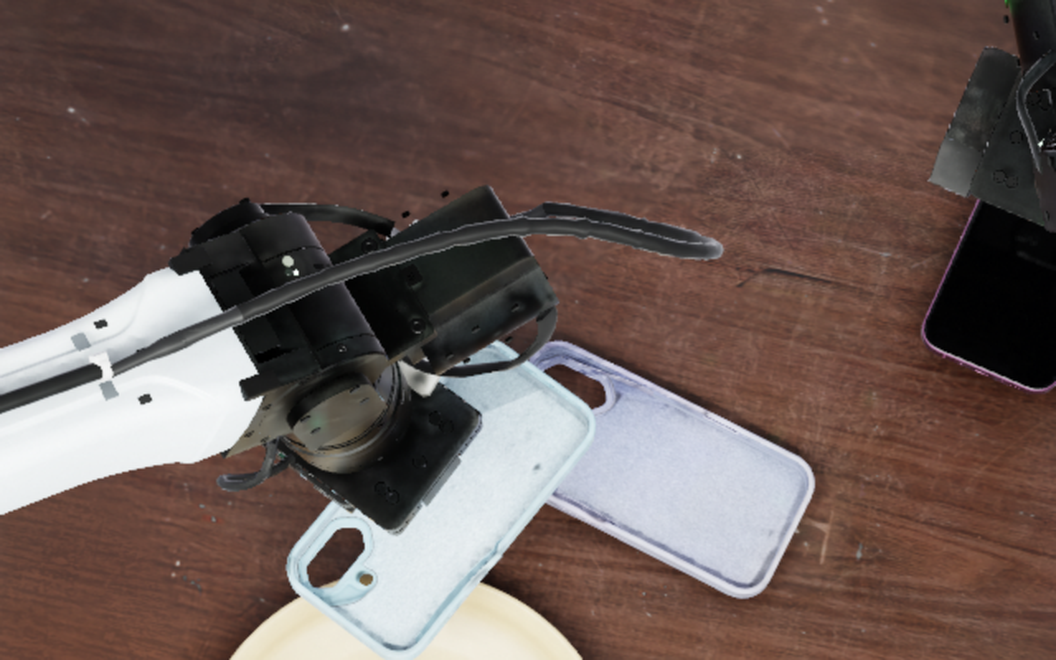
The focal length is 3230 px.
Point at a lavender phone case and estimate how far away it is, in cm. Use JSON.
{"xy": [637, 461], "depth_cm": 156.8}
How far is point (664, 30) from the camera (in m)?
1.65
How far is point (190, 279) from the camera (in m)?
1.20
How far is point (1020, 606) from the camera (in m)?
1.56
